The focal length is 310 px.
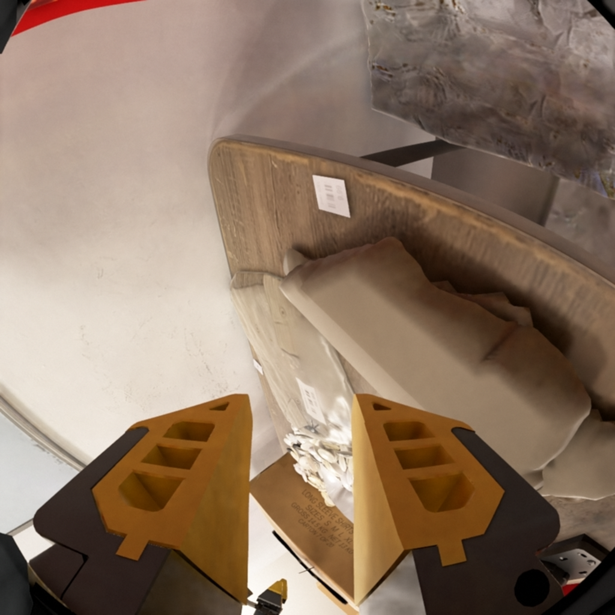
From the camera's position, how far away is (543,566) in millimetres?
23

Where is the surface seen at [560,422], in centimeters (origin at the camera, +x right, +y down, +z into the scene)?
(14.2, 6.4, 12.5)

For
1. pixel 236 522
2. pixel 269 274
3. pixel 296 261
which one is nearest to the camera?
pixel 236 522

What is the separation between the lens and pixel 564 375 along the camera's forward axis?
0.132 metres

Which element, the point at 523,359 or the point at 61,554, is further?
the point at 523,359

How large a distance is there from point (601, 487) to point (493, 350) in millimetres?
153

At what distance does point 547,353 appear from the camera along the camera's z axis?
14.4 cm

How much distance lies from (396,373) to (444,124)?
0.477 metres

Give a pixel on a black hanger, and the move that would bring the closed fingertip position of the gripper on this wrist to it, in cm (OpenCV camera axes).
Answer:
(330, 589), offset (7.5, 88.4, 62.0)

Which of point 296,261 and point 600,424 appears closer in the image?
point 600,424

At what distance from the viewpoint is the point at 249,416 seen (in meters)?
0.091

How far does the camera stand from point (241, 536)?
0.064m

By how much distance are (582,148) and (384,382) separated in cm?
45.5

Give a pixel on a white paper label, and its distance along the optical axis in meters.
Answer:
(327, 202), 0.269 meters

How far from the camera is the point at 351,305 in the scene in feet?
0.751

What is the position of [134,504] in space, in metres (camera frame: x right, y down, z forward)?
(-0.033, 0.037, 0.044)

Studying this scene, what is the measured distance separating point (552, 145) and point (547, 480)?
452mm

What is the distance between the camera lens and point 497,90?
33.8cm

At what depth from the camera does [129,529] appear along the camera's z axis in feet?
0.104
